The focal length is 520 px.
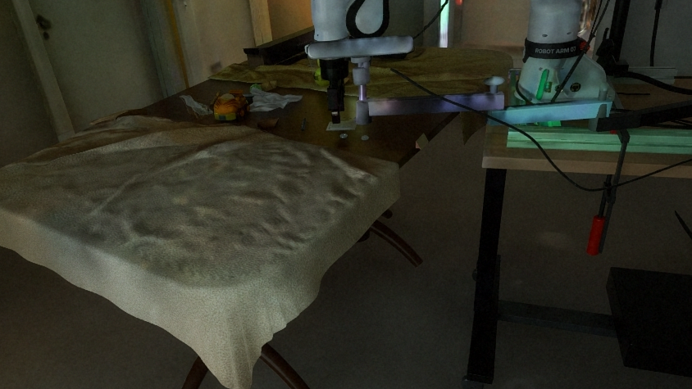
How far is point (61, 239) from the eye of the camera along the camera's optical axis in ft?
3.427

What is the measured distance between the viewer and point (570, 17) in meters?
1.265

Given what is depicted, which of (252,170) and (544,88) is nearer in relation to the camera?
(252,170)

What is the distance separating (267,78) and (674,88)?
3.949 feet

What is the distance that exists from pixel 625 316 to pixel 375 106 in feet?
3.642

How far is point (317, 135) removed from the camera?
55.85 inches

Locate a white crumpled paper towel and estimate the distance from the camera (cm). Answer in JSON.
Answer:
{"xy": [283, 100], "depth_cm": 167.6}

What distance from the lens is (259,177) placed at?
1203 mm

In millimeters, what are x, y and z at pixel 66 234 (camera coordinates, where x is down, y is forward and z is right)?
(84, 1039, -587)

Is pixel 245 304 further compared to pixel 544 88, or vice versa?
pixel 544 88

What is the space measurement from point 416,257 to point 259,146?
96.7 centimetres

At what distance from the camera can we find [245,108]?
63.30 inches

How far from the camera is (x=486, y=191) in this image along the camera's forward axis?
1.528 m

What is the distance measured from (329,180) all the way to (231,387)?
48.7 cm

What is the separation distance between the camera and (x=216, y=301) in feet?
2.800

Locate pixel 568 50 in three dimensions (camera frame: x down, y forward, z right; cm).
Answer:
(-33.5, 129.2, 51.1)

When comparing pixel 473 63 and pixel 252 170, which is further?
pixel 473 63

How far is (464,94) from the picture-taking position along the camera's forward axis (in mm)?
927
